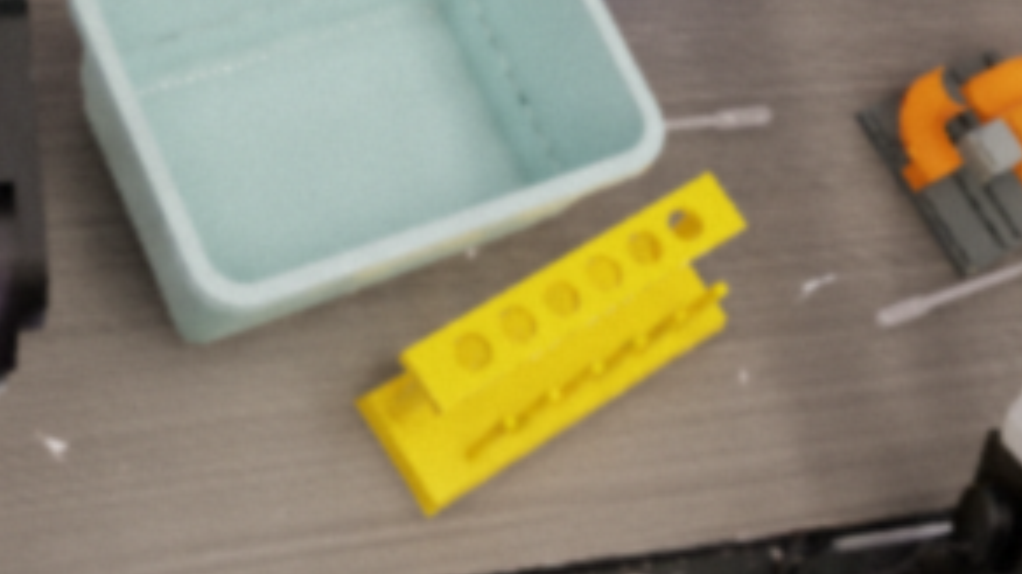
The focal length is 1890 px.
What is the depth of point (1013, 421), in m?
1.030
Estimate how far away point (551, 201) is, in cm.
102.0
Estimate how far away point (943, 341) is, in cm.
122.4
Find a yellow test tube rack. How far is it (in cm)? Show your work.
Pixel: (456, 439)
Edges: (389, 451), (745, 222)
Span in the image = √((745 − 389)² + (451 − 222)²) = 423 px
Physical span ≈ 24.6 cm
Distance from the camera = focal length × physical span ÷ span in the image = 1890 × 24.6 ÷ 423 = 109.9 cm
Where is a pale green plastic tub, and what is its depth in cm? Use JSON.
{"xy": [309, 145], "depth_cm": 115.4}
